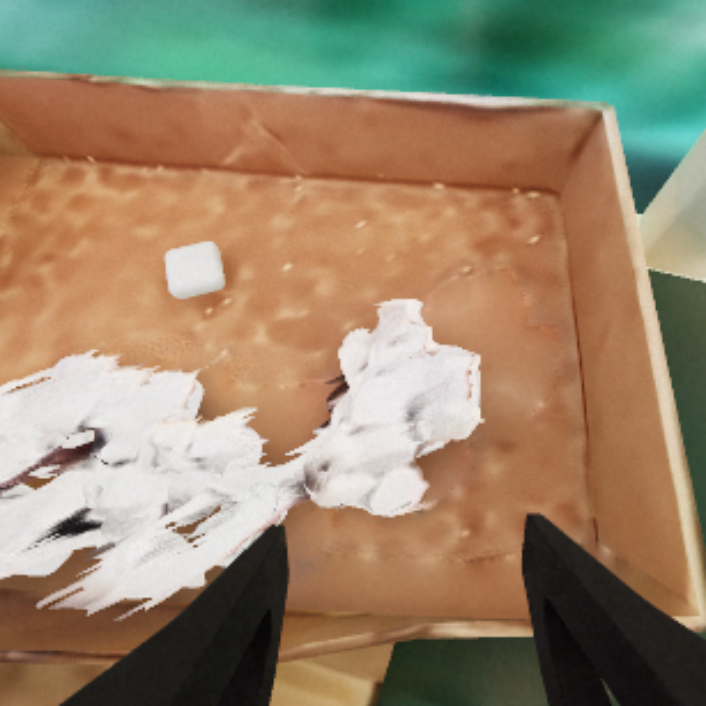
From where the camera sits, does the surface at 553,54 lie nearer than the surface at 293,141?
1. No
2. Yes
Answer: 1
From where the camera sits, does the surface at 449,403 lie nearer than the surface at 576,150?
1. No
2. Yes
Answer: 2
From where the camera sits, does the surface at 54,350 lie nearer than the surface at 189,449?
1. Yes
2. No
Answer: 2
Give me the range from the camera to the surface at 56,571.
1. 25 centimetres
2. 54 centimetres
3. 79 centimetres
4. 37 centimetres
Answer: 1
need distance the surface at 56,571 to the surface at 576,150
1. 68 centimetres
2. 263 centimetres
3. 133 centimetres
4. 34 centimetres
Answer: 4
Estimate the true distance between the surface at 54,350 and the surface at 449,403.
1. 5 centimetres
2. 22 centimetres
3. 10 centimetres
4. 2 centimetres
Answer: 2
